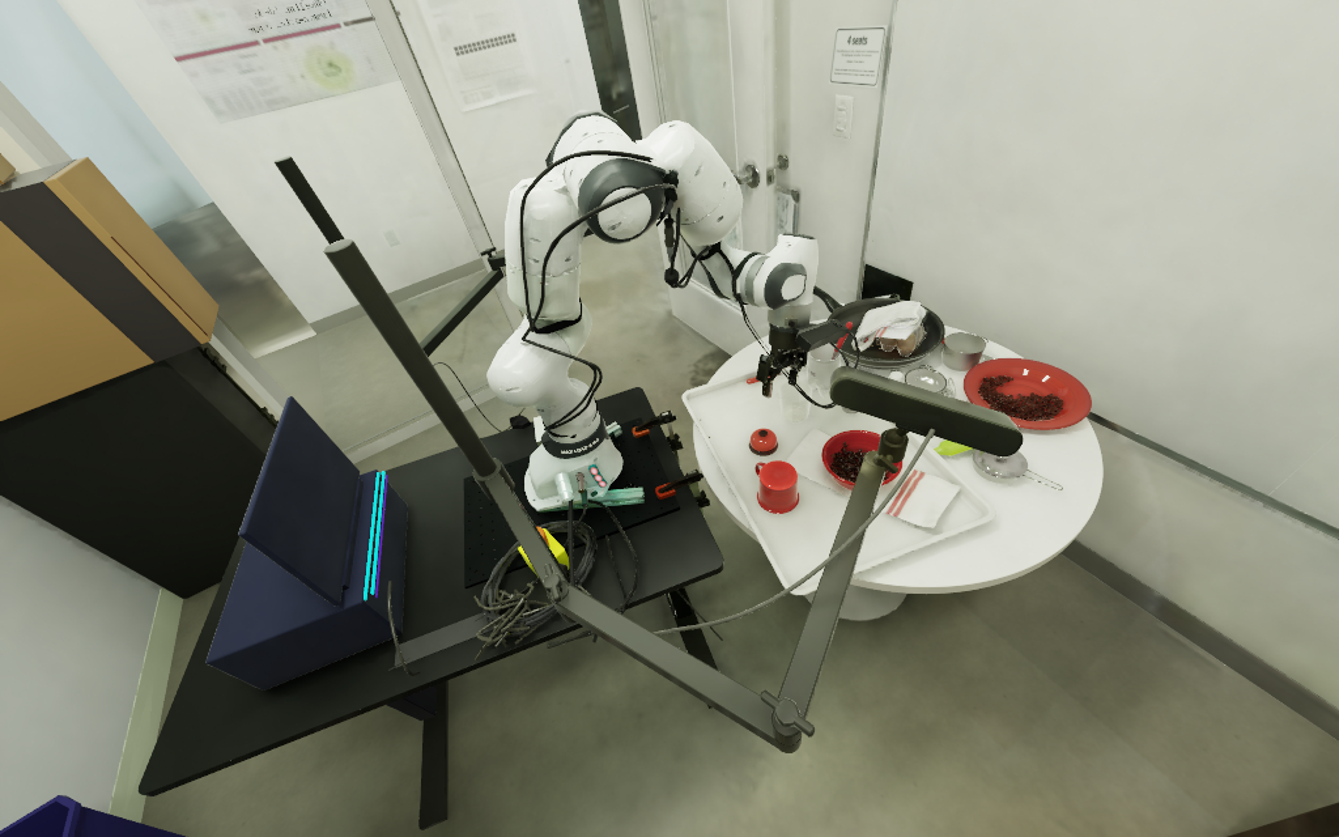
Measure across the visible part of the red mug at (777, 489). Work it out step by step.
Actual size ≈ 11.4 cm
Endpoints: (775, 460), (779, 513)
Size in pixels = √((779 − 775)² + (513 − 460)²) = 53 px
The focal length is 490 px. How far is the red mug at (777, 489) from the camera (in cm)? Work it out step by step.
Depth = focal length × actual size / size in pixels = 490 × 11.4 / 53 = 105.4 cm
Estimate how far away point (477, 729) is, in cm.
152.2
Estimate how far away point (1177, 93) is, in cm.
92.5
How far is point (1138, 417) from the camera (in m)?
1.24
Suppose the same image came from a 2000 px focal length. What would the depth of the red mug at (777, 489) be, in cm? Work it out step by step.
Depth = focal length × actual size / size in pixels = 2000 × 11.4 / 53 = 430.2 cm
